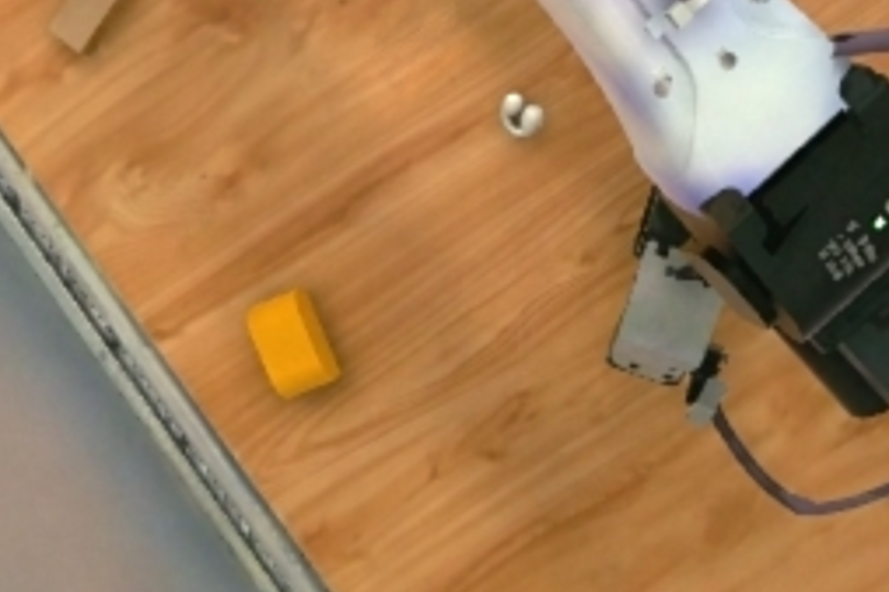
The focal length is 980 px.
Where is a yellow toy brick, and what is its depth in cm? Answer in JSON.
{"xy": [285, 355], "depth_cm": 59.1}
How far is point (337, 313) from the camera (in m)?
0.63
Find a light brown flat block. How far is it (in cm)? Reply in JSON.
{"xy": [92, 12], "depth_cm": 60.0}
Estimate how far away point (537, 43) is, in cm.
60.9
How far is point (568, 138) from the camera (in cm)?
61.6
